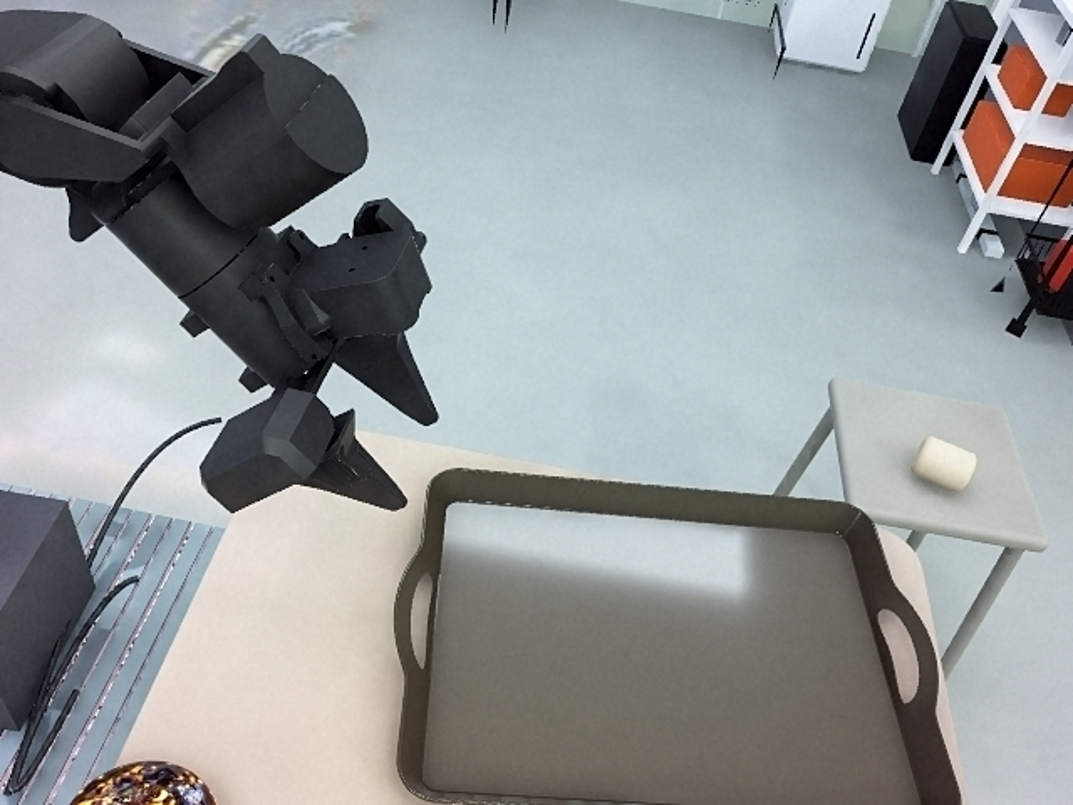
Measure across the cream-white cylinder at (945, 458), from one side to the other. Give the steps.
Real size ≈ 6.8 cm
Edges: (935, 483), (952, 444)
Size in the image = sqrt((952 - 935)^2 + (483 - 444)^2) = 43 px
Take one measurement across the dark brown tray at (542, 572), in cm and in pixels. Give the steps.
Real size ≈ 42.1 cm
Edges: (394, 636), (930, 636)
Size in the image = 930 - 394 = 536 px
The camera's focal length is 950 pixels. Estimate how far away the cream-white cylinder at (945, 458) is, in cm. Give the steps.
Distance = focal length * real size / size in the image = 950 * 6.8 / 43 = 150.2 cm
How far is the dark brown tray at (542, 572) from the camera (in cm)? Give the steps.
Distance = focal length * real size / size in the image = 950 * 42.1 / 536 = 74.6 cm
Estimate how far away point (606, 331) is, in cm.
244.7
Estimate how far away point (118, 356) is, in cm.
215.8
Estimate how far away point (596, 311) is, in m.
2.501
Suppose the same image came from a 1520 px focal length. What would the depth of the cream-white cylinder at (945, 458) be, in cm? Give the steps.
Distance = focal length * real size / size in the image = 1520 * 6.8 / 43 = 240.4 cm
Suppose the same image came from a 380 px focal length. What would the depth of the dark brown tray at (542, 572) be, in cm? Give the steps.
Distance = focal length * real size / size in the image = 380 * 42.1 / 536 = 29.8 cm
